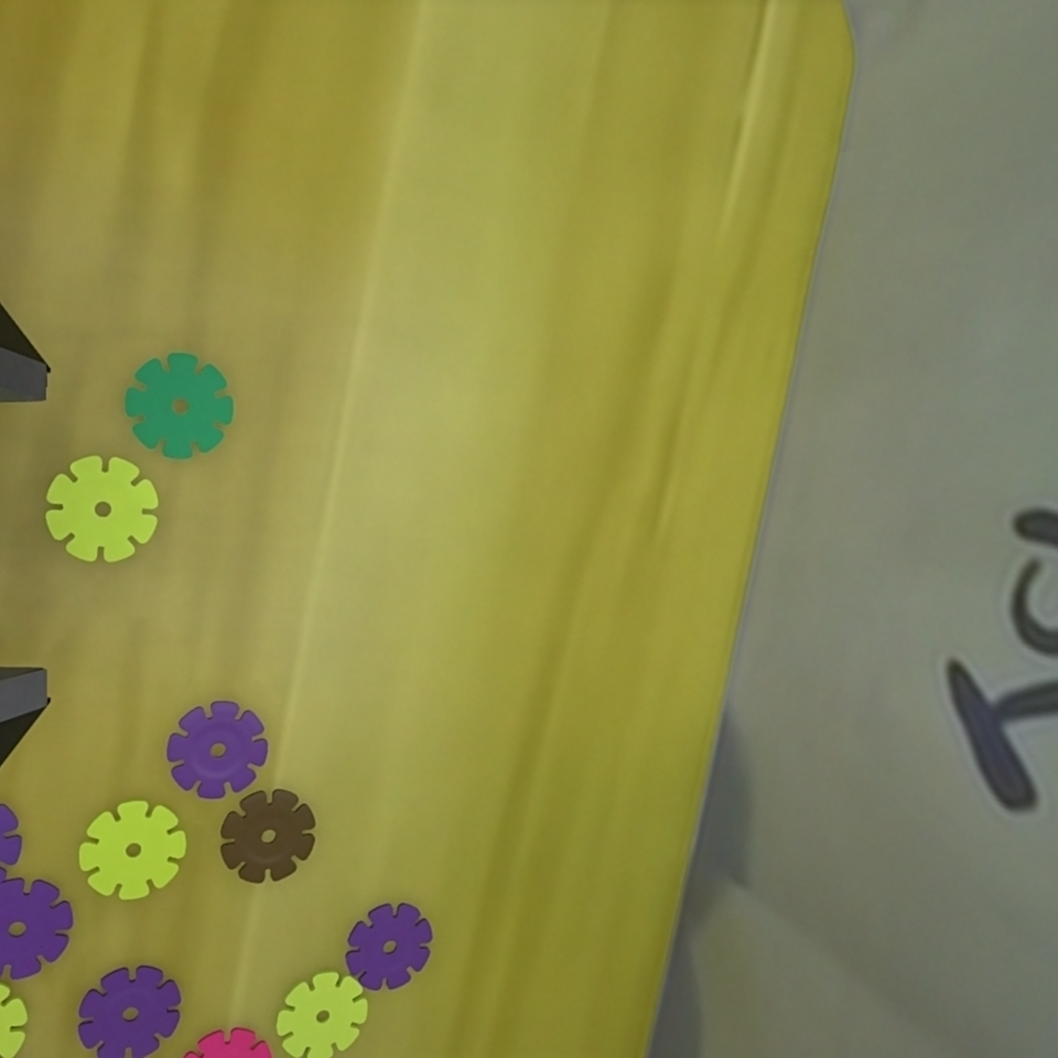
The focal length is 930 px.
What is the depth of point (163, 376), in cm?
28.3
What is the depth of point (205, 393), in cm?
28.8
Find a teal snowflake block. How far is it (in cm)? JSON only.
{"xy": [169, 425], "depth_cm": 28.5}
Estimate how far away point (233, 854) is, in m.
0.308
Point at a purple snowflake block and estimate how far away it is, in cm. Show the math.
Pixel: (99, 1003)
Opposite edges: (78, 1011), (179, 1011)
Size in pixels = 179 - 78 = 101 px
Real size: about 3.2 cm
Distance = focal length * real size / size in pixels = 930 * 3.2 / 101 = 29.5 cm
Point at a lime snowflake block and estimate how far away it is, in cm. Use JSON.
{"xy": [104, 489], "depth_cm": 28.1}
